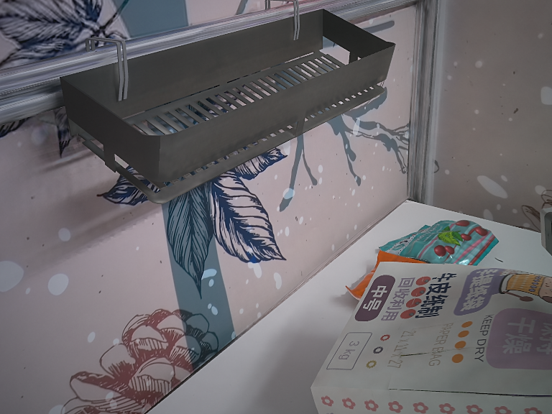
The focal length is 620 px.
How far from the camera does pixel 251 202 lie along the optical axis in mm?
874

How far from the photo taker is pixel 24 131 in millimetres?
564

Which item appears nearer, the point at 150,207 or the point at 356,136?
the point at 150,207

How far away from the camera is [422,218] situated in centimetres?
116.0

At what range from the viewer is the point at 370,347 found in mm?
630

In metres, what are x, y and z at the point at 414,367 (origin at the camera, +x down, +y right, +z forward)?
(0.148, 0.128, 0.577)

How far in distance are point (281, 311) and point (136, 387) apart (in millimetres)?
249

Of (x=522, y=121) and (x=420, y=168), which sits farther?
(x=420, y=168)

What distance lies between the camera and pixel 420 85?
3.867ft

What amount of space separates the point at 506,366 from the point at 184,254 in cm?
40.5

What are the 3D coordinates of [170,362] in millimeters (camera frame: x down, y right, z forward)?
(196, -133, 786)

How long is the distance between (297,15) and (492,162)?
1.920 ft

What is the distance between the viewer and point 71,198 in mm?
623

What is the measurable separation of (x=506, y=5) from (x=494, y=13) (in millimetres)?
24

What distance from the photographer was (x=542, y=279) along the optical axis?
61.2 cm

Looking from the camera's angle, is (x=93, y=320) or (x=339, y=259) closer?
(x=93, y=320)

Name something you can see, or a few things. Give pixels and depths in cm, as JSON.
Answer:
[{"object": "dark hanging basket", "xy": [127, 81], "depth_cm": 56.0}]

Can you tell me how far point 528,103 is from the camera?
1.083 meters
